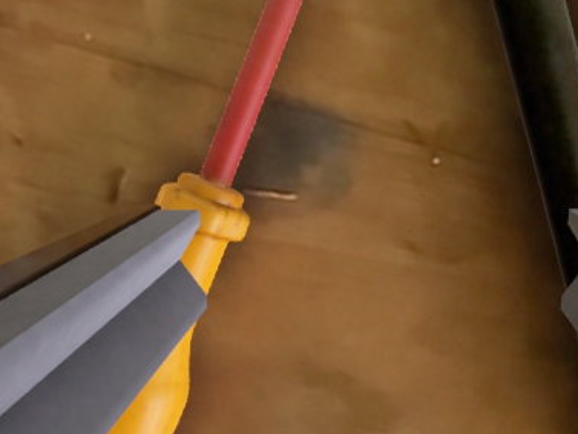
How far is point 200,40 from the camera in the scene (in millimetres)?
178

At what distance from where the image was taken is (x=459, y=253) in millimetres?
169

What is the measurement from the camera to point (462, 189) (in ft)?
0.550

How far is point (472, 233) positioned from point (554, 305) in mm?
32

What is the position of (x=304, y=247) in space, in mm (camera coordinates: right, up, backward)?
(5, -9, -176)

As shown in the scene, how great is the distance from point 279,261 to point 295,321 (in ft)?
0.061

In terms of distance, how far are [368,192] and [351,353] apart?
1.91 inches

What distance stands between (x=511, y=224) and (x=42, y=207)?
0.140 m

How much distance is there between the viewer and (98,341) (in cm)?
8.3

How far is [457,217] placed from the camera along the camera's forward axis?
0.552 ft

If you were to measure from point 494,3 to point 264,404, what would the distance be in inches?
5.21

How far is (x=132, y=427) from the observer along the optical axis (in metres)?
0.158

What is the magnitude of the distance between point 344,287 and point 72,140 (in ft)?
0.300

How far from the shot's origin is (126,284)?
8.4cm

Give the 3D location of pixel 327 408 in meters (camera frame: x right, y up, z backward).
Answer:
(0.012, -0.058, -0.178)

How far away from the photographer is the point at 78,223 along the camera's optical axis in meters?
0.188

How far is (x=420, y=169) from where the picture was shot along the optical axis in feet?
0.556

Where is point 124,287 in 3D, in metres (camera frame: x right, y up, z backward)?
(-0.022, -0.010, -0.084)
